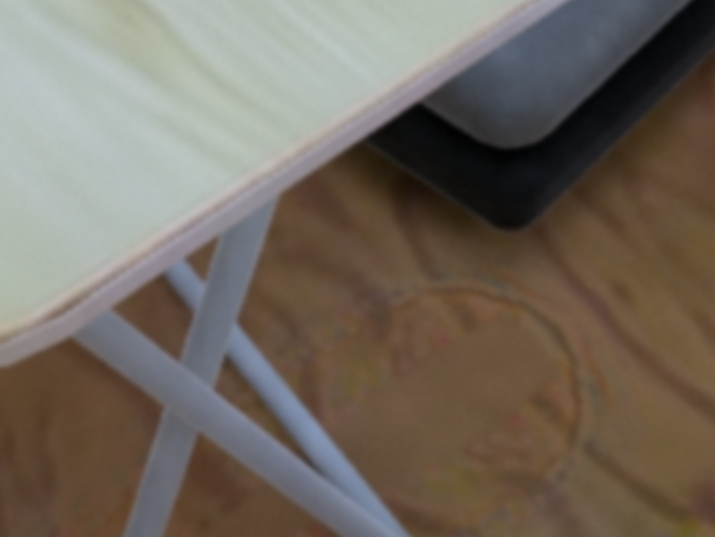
Input: Are the camera and point <489, 144> less than 80 cm apart? Answer yes or no.
Output: No
Input: Estimate the distance from the camera to point <540, 138>. Reply in plain English.
Output: 138 cm, roughly.
Input: camera to point <576, 163> distance pls
Reply in plain English.
Output: Close to 140 cm.
